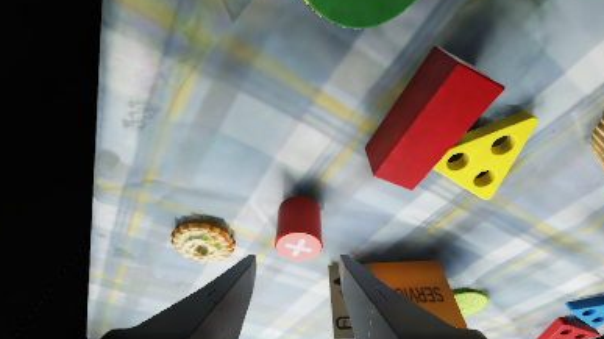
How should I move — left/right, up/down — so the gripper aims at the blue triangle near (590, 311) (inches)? right: 10.5 inches, then down: 4.4 inches
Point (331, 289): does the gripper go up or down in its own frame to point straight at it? down
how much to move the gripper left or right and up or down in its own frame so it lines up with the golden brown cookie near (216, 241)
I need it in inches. left: 2.2 inches, then down: 0.5 inches
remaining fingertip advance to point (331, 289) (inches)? 1.3 inches
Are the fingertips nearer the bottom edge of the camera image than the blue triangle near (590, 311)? no
